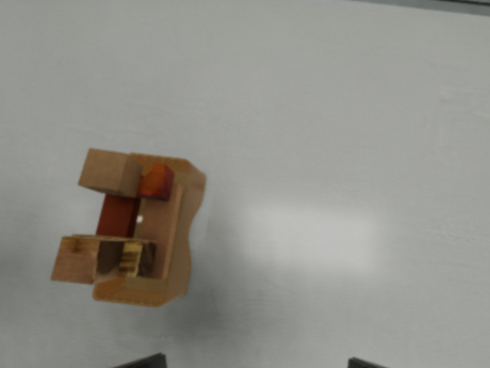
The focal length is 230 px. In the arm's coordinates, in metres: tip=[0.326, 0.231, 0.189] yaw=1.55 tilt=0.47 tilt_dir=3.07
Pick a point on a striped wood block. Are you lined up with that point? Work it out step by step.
Striped wood block: pixel (139, 254)
Where the gripper would land: (253, 282)
Offset right in the image: about -0.093 m
Offset up in the image: about 0.040 m
Image right, in the arm's axes = (cos(yaw), sin(yaw)) = (cos(1.55), sin(1.55)) = (0.021, 1.000)
Image up, in the arm's axes = (-sin(yaw), cos(yaw)) = (-1.000, 0.021)
Move = offset right * image right + offset up * image up = -0.093 * (0.021, 1.000) + 0.040 * (-1.000, 0.021) = (-0.042, -0.092) m
Goal = tip + move = (0.326, 0.231) + (-0.042, -0.092) = (0.284, 0.139) m
Distance to move = sqrt((-0.042)^2 + (-0.092)^2) = 0.101 m
Lined up (within 0.02 m)? 0.101 >= 0.02, so no
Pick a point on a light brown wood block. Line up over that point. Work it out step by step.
Light brown wood block: pixel (153, 217)
Where the gripper would land: (253, 282)
Offset right in the image: about -0.096 m
Offset up in the image: about 0.073 m
Image right, in the arm's axes = (cos(yaw), sin(yaw)) = (cos(1.55), sin(1.55)) = (0.021, 1.000)
Image up, in the arm's axes = (-sin(yaw), cos(yaw)) = (-1.000, 0.021)
Move = offset right * image right + offset up * image up = -0.096 * (0.021, 1.000) + 0.073 * (-1.000, 0.021) = (-0.075, -0.094) m
Goal = tip + move = (0.326, 0.231) + (-0.075, -0.094) = (0.251, 0.137) m
Distance to move = sqrt((-0.075)^2 + (-0.094)^2) = 0.120 m
Lined up already (within 0.02 m)? 0.120 >= 0.02, so no
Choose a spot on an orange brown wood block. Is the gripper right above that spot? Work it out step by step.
Orange brown wood block: pixel (150, 190)
Where the gripper would land: (253, 282)
Offset right in the image: about -0.089 m
Offset up in the image: about 0.092 m
Image right, in the arm's axes = (cos(yaw), sin(yaw)) = (cos(1.55), sin(1.55)) = (0.021, 1.000)
Image up, in the arm's axes = (-sin(yaw), cos(yaw)) = (-1.000, 0.021)
Move = offset right * image right + offset up * image up = -0.089 * (0.021, 1.000) + 0.092 * (-1.000, 0.021) = (-0.094, -0.087) m
Goal = tip + move = (0.326, 0.231) + (-0.094, -0.087) = (0.232, 0.144) m
Distance to move = sqrt((-0.094)^2 + (-0.087)^2) = 0.128 m
Lined up (within 0.02 m)? 0.128 >= 0.02, so no
